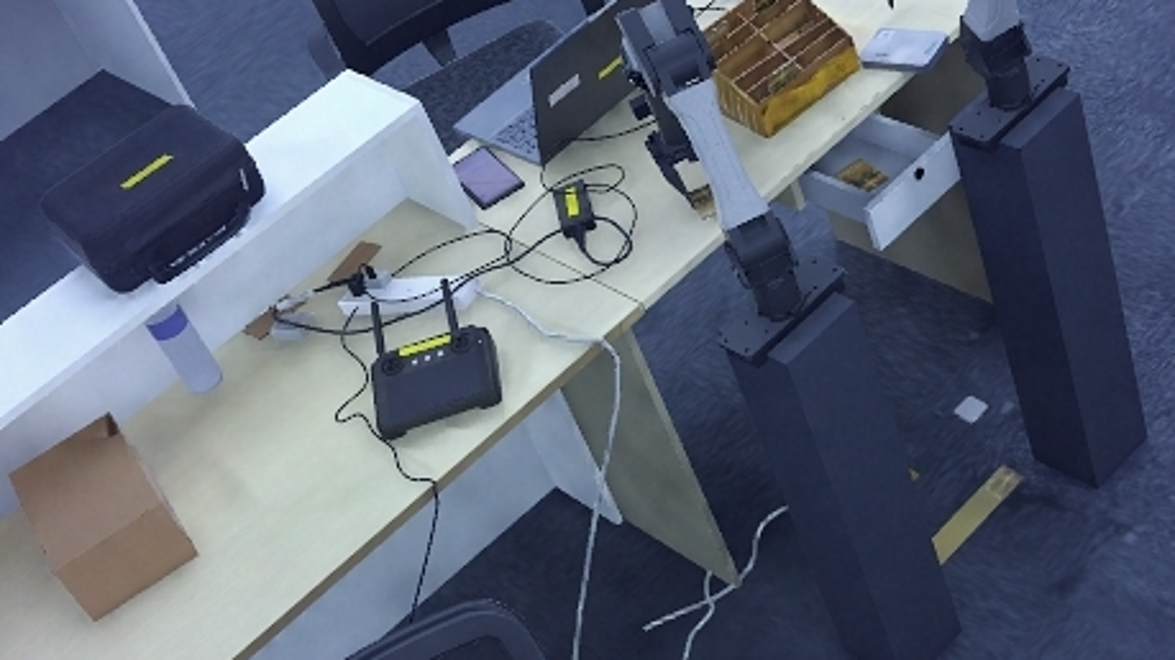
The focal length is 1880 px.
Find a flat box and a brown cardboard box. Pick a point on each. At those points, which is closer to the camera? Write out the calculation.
Flat box: pixel (894, 44), depth ~ 298.8 cm
Brown cardboard box: pixel (108, 535), depth ~ 257.0 cm
Comparison: 257.0 < 298.8
Closer to the camera: brown cardboard box
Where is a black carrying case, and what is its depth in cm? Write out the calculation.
Pixel: (203, 193)
Opposite edges: (76, 258), (242, 144)
Apparent size = sqrt((242 - 76)**2 + (258 - 144)**2) = 201 px
True size ~ 29.0 cm
Depth = focal length * true size / apparent size = 1880 * 29.0 / 201 = 271.2 cm
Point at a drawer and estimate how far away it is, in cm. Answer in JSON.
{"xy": [922, 177], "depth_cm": 282.7}
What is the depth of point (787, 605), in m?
3.234
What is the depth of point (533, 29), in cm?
396.3
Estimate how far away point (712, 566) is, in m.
3.311
